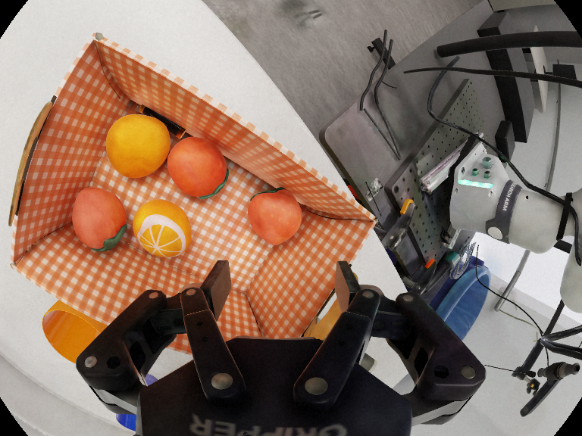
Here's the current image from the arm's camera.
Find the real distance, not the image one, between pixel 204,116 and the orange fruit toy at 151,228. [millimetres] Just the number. 98
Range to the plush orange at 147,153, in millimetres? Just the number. 150
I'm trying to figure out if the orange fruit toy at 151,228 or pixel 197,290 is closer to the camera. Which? pixel 197,290
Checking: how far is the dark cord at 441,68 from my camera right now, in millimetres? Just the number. 188
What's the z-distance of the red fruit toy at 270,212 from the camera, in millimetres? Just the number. 197
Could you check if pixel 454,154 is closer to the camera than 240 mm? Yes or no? no
